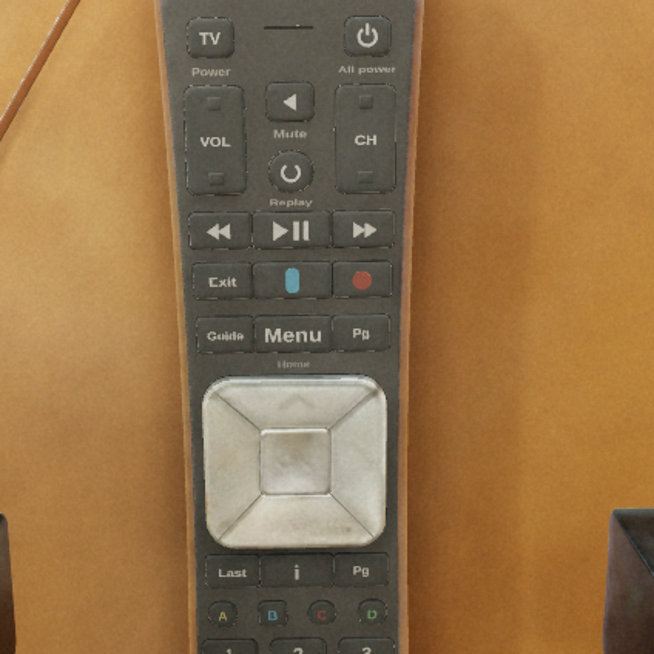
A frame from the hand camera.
the black remote control at pixel (269, 346) depth (from camera)	20.9cm
the point at (400, 537) distance from lens	22.4cm
depth of the point at (540, 145)	22.7cm
depth at the point at (22, 2)	21.7cm
sensor-to-point at (119, 492) distance	24.8cm
